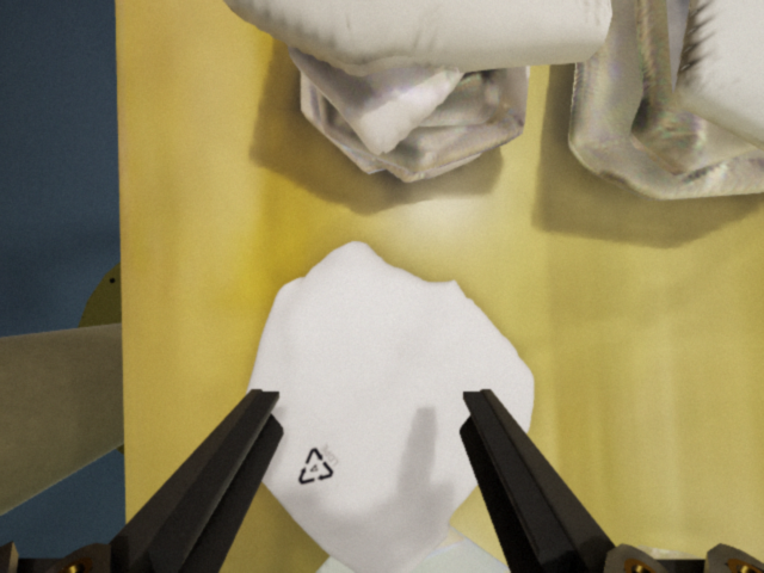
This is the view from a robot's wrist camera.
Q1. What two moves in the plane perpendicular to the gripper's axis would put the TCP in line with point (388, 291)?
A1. right: 9mm; up: 35mm

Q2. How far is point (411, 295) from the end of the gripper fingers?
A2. 71mm

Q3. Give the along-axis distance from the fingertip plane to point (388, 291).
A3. 57mm

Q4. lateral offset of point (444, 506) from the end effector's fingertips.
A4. right: 45mm

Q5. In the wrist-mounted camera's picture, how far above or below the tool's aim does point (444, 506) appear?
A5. down: 98mm

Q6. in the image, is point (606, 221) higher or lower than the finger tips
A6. higher

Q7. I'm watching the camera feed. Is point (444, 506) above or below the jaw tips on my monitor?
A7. below

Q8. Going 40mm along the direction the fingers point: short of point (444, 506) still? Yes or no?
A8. no

